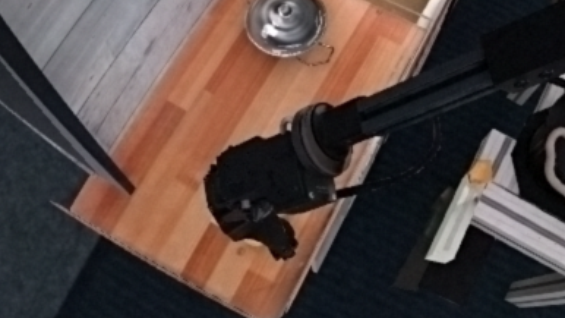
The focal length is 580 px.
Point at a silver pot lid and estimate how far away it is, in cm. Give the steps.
Location: (277, 10)
Opposite edges: (245, 21), (326, 21)
Size in the image = 326 − 245 = 81 px
Physical size ≈ 9.1 cm
Depth = focal length × physical size ÷ size in the image = 580 × 9.1 ÷ 81 = 65.2 cm
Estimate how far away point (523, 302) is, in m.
1.066
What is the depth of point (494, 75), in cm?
29.0
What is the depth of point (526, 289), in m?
1.026
